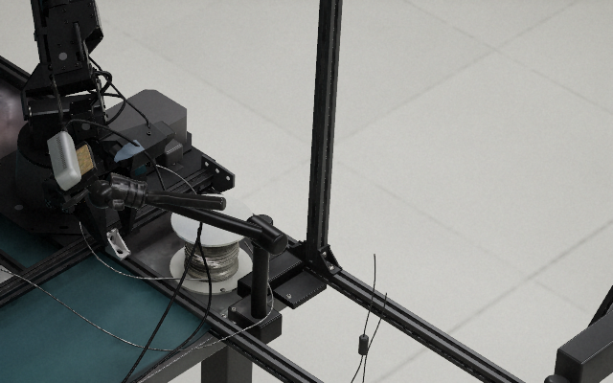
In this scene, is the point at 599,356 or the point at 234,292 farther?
the point at 234,292

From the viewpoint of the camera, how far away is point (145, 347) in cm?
296.0

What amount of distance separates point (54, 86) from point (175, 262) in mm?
293

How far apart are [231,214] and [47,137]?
0.846 feet

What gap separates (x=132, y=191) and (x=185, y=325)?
23.0cm

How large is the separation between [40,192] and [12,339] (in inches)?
8.85

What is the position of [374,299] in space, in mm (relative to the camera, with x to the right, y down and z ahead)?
(85, 135, 3100)

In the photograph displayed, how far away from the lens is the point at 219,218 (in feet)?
9.677

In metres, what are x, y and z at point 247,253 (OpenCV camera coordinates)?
(-0.076, 0.079, 3.194)

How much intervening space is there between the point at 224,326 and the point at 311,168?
8.72 inches

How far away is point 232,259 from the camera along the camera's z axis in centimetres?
313.0

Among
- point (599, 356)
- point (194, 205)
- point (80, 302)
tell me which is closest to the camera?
point (599, 356)

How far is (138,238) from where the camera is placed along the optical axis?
3.209 meters

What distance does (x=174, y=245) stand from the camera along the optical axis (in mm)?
3201

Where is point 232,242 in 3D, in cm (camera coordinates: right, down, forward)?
(-9.2, 6.4, 308.4)

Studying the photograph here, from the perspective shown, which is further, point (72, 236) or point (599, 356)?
point (72, 236)

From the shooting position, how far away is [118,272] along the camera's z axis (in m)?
3.107

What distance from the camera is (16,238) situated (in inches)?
125.78

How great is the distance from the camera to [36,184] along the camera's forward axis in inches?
124.83

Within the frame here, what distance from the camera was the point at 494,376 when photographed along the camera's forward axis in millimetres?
2994

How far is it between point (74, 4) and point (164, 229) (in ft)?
1.113

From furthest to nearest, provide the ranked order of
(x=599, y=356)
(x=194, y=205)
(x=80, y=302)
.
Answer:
(x=80, y=302) > (x=194, y=205) > (x=599, y=356)

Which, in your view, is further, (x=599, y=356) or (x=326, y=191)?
(x=326, y=191)
